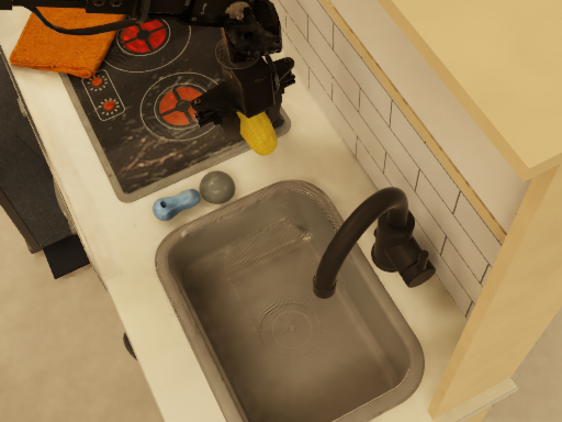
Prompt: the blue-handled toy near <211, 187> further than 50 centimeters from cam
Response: Yes

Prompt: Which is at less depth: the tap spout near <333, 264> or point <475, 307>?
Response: Point <475, 307>

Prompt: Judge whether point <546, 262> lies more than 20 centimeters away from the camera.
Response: Yes

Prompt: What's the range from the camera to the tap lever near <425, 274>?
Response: 64.7 centimeters

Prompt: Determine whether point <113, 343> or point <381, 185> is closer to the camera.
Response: Point <381, 185>

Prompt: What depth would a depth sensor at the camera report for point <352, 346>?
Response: 73.0 centimeters

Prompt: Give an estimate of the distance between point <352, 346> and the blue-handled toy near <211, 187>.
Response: 20.5 centimeters

